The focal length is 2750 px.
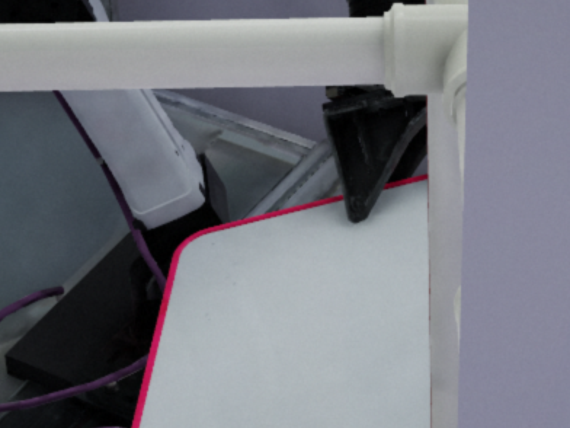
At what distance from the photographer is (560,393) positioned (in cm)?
81.5

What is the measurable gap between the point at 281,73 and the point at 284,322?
923 millimetres

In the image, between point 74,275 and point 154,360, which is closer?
point 154,360

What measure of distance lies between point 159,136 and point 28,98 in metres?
0.476

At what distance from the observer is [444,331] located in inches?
52.39

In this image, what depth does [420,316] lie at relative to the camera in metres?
1.868

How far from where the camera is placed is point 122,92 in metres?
2.034

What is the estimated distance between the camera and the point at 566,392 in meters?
0.819

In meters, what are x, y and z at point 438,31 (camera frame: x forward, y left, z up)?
(1.001, -0.056, 0.066)

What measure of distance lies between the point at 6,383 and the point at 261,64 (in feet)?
4.039

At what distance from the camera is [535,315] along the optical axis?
2.557 feet

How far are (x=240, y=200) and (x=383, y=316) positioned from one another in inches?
20.12

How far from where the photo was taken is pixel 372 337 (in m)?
1.870

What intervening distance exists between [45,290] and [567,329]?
4.835 feet

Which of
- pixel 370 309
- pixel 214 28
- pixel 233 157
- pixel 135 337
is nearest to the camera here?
pixel 214 28

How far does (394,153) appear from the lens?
1.967 meters

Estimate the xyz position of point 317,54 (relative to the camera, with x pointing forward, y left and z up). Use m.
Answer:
(1.005, -0.012, 0.058)

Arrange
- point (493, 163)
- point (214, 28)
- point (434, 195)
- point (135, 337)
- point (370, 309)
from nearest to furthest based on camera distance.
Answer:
point (493, 163), point (214, 28), point (434, 195), point (370, 309), point (135, 337)

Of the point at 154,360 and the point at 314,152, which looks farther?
the point at 314,152

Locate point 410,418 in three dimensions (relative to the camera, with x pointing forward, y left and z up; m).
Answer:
(1.786, -0.082, -0.133)

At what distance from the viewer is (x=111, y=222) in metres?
2.361

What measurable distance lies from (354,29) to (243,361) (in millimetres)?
915

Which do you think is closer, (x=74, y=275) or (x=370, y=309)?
(x=370, y=309)
